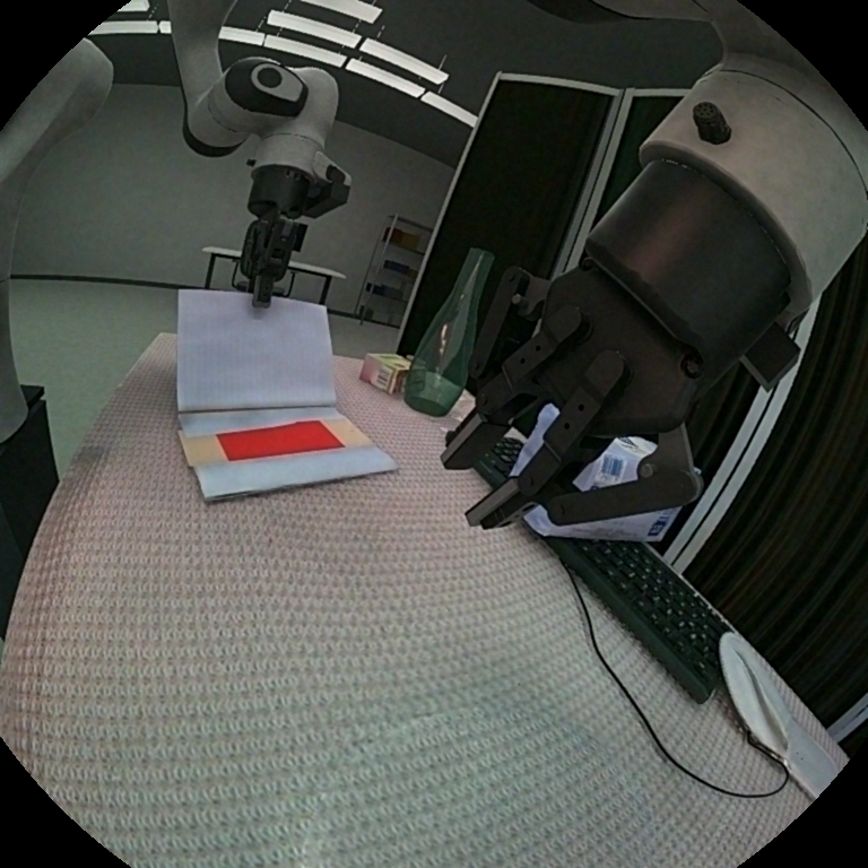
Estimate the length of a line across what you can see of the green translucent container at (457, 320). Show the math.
Actual size ≈ 26.9 cm
Edges: (423, 413), (484, 250)
Size in the image = √((484 - 423)² + (413 - 250)²) = 174 px
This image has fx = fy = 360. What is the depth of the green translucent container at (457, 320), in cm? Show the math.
Distance = focal length × actual size / size in the image = 360 × 26.9 / 174 = 55.7 cm
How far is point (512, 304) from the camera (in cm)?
16.2
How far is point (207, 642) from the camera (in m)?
0.150
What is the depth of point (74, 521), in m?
0.162
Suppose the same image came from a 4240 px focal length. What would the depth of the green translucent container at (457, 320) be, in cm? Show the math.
Distance = focal length × actual size / size in the image = 4240 × 26.9 / 174 = 655.5 cm
